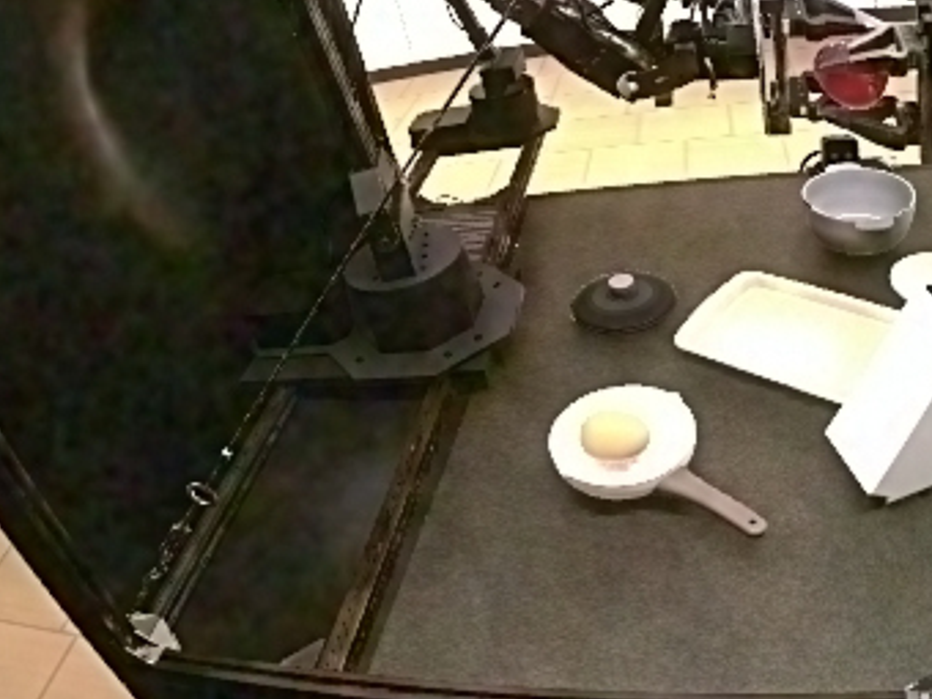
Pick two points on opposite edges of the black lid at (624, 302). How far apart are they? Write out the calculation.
Actual size ≈ 11.1 cm
Opposite edges: (570, 302), (677, 302)
Size in the image = 677 - 570 = 107 px
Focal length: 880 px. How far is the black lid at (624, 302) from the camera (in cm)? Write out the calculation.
Distance from the camera = focal length · actual size / size in the image = 880 · 11.1 / 107 = 91.3 cm
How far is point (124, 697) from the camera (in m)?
1.61
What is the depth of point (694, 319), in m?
0.81
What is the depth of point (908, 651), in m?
0.48
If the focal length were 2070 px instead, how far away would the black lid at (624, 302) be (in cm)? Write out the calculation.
Distance from the camera = focal length · actual size / size in the image = 2070 · 11.1 / 107 = 214.7 cm
